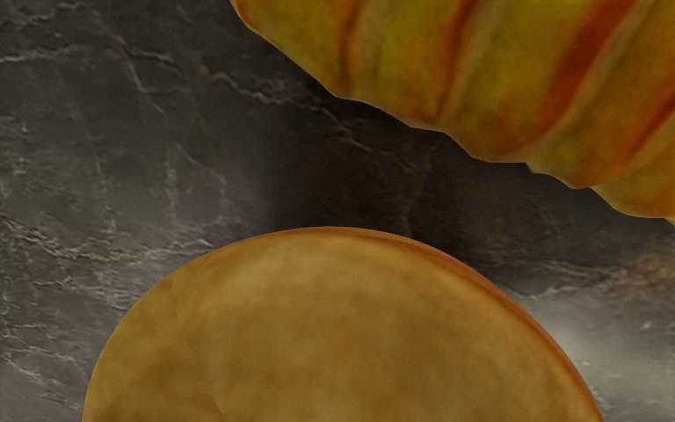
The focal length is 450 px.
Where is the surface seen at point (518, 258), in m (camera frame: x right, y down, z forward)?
(0.047, 0.013, 0.119)

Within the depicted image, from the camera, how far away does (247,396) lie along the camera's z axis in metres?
0.07

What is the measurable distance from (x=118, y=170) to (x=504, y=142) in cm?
11.1

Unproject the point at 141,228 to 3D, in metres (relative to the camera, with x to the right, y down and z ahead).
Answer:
(-0.062, 0.005, 0.143)

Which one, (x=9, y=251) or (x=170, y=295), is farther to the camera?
(x=9, y=251)

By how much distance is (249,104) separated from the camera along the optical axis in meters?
0.12

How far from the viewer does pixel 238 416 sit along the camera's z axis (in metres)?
0.07

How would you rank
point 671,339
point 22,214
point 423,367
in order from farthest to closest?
1. point 22,214
2. point 671,339
3. point 423,367

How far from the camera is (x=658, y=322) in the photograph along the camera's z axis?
117 mm

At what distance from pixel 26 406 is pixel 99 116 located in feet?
0.46

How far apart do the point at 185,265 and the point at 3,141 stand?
10.4 cm

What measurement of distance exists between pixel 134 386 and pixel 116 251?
0.08 m

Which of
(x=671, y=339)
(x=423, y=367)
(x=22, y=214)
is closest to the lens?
(x=423, y=367)

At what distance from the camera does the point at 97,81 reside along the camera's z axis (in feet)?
0.42

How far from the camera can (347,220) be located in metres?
0.13

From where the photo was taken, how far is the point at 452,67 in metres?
0.07

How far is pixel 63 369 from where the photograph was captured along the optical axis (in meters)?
0.18

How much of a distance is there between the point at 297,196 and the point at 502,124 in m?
0.07

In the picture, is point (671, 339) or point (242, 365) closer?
point (242, 365)

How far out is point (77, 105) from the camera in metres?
0.13

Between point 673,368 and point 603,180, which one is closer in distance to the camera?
point 603,180

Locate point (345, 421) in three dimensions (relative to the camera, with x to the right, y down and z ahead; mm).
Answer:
(1, 30, 64)

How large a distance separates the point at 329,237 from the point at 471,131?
34mm
